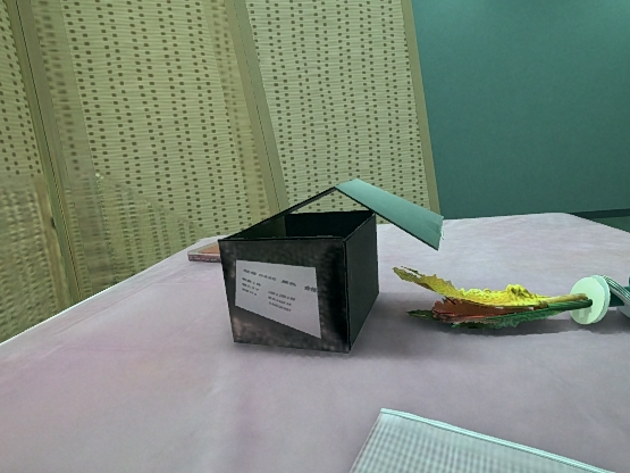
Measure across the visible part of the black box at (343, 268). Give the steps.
True size ~ 18.5 cm
Endpoints: (230, 320), (442, 223)
Size in the image = sqrt((442 - 230)**2 + (320 - 223)**2) = 233 px
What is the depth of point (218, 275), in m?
0.459
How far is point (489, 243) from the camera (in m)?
0.498
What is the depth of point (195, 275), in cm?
46.8
